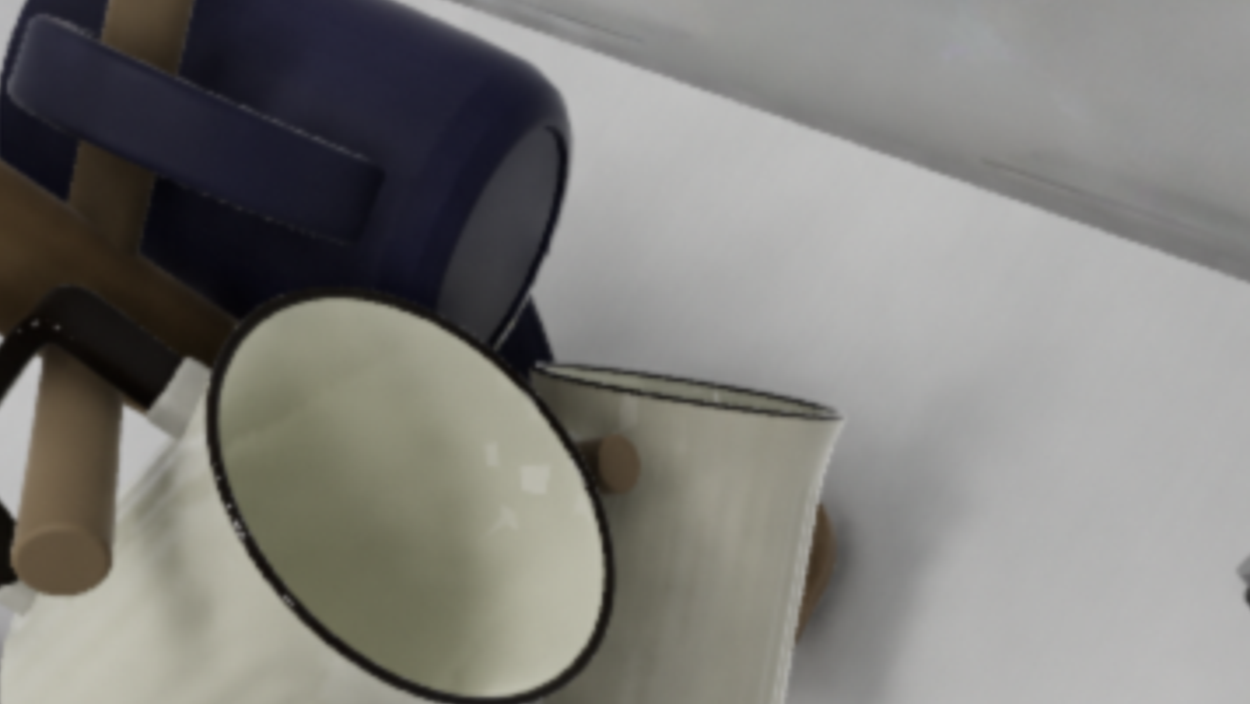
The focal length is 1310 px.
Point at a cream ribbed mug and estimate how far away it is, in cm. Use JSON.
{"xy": [292, 548], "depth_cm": 29.1}
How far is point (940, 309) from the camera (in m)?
0.44
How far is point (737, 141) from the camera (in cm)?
49.2
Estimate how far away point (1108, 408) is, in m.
0.40
